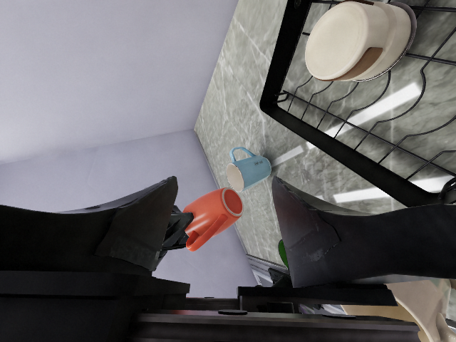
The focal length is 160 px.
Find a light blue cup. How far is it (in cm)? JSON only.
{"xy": [237, 176], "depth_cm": 48.4}
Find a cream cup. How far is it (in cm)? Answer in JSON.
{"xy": [360, 47], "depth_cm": 15.2}
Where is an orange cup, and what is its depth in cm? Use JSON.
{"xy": [206, 221], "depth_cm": 28.1}
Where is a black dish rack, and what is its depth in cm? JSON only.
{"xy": [269, 92], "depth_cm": 32.2}
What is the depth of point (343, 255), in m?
0.061
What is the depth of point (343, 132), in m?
0.285
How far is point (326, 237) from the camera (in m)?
0.069
